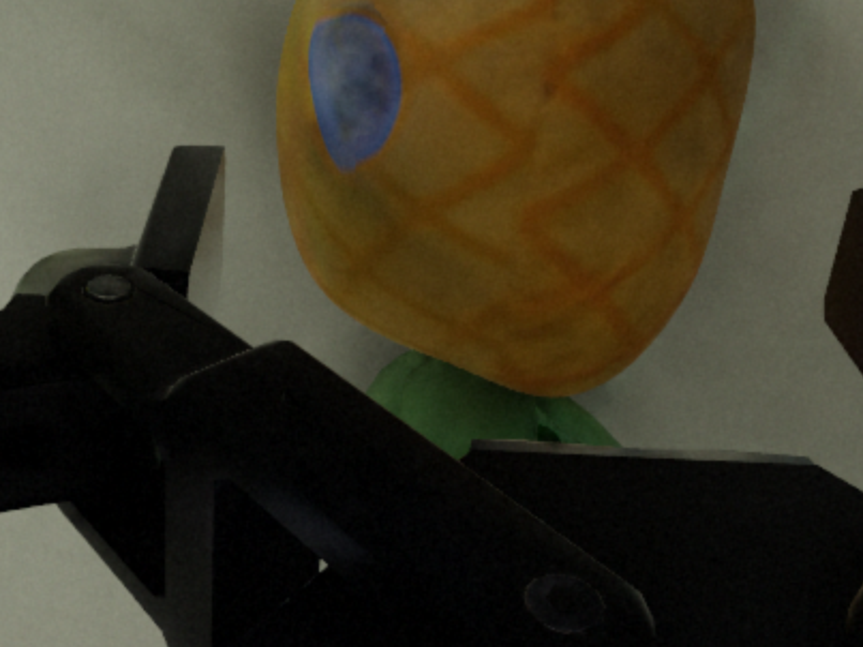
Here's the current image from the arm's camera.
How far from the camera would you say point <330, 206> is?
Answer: 7 inches
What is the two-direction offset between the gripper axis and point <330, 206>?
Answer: 1 inch to the left, then 0 inches down
